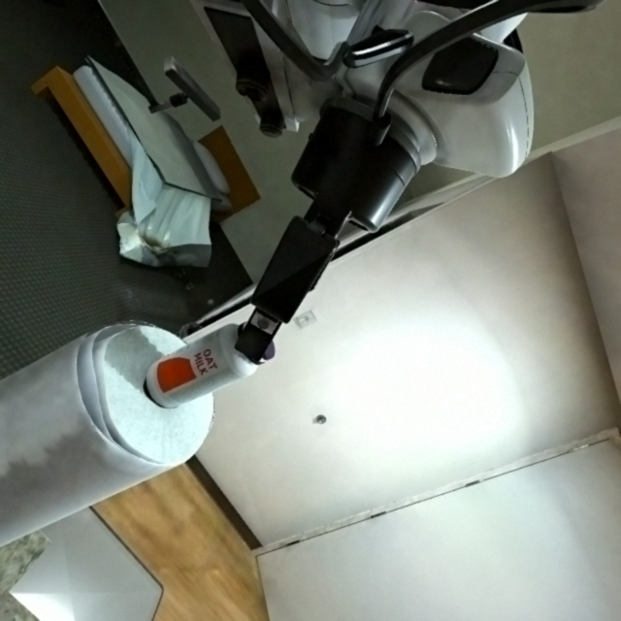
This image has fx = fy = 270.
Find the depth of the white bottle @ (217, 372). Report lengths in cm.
21.8 centimeters or so.
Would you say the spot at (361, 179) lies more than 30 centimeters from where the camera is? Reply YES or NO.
NO.
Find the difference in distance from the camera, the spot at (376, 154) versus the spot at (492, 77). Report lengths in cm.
4.5 centimeters.
